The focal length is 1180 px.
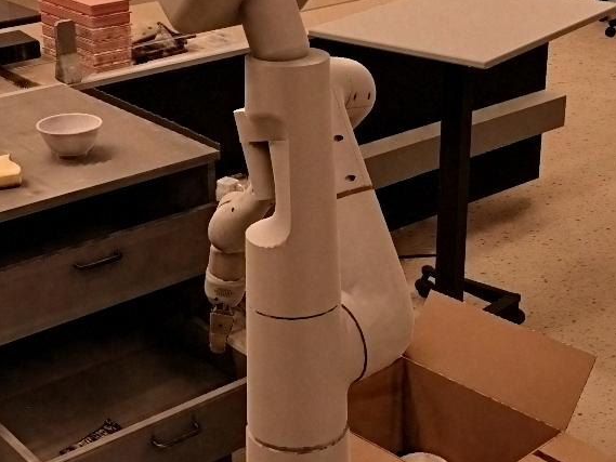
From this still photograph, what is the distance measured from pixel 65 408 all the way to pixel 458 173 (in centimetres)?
122.5

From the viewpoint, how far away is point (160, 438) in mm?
2206

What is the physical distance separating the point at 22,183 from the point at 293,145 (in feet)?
2.730

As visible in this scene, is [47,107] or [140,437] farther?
[47,107]

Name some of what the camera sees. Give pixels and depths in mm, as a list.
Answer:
- white bowl (74,145): 2315 mm

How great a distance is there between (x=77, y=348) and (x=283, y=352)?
1.016 meters

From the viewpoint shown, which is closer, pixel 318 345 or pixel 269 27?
pixel 269 27

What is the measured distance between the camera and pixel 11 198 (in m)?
2.167

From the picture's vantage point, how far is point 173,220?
2.375 meters

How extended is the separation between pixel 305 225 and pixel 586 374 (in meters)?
1.102

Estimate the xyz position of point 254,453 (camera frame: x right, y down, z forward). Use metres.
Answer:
(-0.080, 0.336, 1.794)

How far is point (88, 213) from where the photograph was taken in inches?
103.84

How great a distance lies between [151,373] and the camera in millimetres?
2508

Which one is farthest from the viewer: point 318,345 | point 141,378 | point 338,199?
point 141,378

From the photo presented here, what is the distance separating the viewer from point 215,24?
5.260 feet

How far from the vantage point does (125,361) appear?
255.0 cm

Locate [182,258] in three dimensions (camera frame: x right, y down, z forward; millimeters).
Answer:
(-256, 55, 2420)

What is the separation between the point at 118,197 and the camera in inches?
104.19
